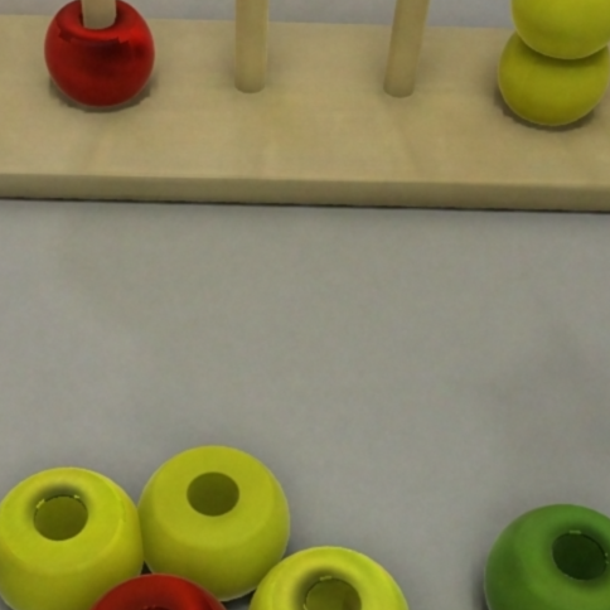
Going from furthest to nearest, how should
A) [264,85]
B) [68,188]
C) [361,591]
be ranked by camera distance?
[264,85]
[68,188]
[361,591]

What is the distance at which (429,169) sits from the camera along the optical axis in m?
0.273

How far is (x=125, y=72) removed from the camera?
0.273 meters

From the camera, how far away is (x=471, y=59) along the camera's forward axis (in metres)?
0.307

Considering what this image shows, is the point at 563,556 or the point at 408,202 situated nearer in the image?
the point at 563,556

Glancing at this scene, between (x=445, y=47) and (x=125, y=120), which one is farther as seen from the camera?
(x=445, y=47)

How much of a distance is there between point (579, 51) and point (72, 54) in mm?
124

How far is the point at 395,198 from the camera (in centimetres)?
27.4

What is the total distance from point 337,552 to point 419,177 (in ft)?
0.380

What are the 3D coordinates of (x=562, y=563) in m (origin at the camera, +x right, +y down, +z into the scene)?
(0.047, 0.047, 0.198)

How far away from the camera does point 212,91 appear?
29.0cm

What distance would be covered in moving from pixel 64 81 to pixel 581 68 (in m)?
0.129

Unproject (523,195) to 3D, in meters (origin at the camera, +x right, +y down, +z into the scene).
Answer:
(0.054, -0.027, 0.274)

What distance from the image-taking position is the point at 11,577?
18.0cm

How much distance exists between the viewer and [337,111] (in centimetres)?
28.7

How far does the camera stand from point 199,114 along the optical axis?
11.13 inches
